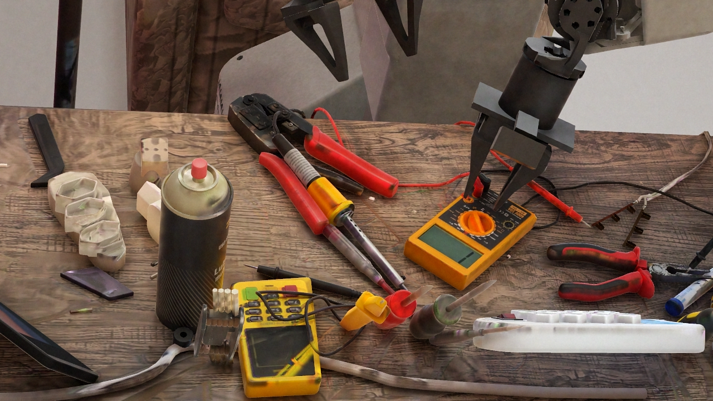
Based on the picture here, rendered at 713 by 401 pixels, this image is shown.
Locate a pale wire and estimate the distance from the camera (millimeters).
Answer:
(710, 145), 1372 millimeters

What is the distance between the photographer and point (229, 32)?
2094mm

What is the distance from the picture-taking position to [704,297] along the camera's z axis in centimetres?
120.8

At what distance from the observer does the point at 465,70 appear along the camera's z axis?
4.998 ft

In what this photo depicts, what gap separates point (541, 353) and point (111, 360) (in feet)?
1.27

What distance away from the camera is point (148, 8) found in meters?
2.02

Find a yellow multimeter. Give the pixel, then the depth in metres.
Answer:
[455, 252], 1.158 metres

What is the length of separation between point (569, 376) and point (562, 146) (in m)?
0.21

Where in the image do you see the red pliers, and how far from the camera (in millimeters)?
[639, 277], 1176 millimeters

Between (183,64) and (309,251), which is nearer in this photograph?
(309,251)

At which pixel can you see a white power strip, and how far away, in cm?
[542,336], 102.3 cm

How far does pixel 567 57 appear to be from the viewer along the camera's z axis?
1.08 metres

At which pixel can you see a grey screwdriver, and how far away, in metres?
(429, 321), 1.053 metres

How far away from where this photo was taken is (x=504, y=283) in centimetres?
117.1

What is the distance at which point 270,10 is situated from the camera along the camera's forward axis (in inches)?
79.02

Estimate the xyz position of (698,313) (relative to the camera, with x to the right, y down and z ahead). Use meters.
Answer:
(0.313, 0.103, 1.107)

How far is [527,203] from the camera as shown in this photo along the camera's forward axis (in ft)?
4.12

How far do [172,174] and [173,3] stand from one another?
3.646 ft

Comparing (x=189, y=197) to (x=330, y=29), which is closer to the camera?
(x=189, y=197)

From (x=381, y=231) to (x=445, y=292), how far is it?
92 millimetres

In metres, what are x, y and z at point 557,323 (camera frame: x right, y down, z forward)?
(0.171, 0.105, 1.033)

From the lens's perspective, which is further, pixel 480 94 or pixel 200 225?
pixel 480 94
